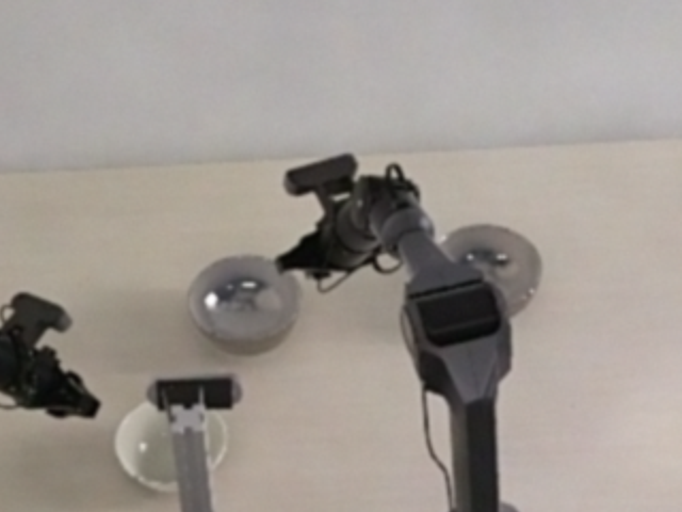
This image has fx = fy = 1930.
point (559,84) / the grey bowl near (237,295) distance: 0.52 m
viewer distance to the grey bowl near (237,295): 2.45 m
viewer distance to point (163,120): 2.59 m
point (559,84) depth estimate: 2.58 m
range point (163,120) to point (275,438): 0.50 m
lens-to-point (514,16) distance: 2.49 m
